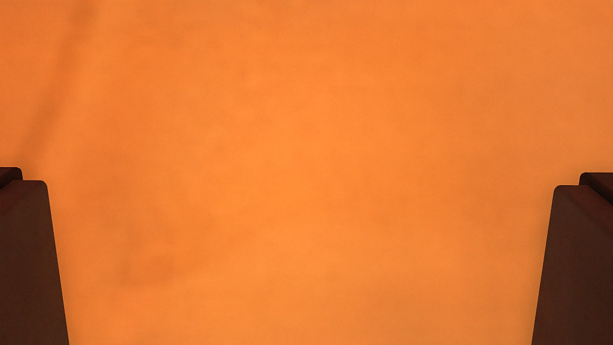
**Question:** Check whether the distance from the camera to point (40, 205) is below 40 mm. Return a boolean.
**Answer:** False

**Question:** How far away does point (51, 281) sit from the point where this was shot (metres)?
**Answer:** Approx. 0.063 m.

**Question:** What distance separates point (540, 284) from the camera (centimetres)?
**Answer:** Approx. 6.5 cm.

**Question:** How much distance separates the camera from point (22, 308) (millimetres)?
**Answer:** Approx. 57 mm.

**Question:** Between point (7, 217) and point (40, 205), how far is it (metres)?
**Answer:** Approx. 0.007 m.

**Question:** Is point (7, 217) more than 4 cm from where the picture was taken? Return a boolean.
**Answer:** True

